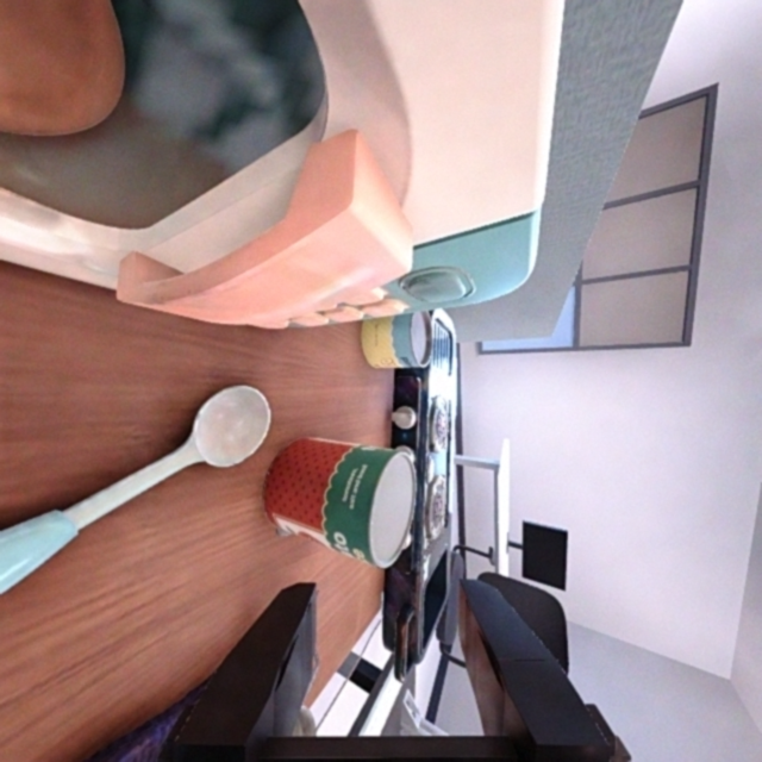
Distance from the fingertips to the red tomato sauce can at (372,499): 4.4cm.
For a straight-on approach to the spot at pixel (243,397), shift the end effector 8.1cm left and 6.8cm up.
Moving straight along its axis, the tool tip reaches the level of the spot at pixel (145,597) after 2.1cm.
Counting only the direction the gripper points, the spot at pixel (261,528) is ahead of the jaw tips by 7.3cm.
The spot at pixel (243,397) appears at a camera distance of 15.0cm.
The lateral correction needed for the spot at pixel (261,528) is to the left.
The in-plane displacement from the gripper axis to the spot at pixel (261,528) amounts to 8.0cm left and 1.9cm down.
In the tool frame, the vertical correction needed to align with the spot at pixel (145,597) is 1.8cm down.
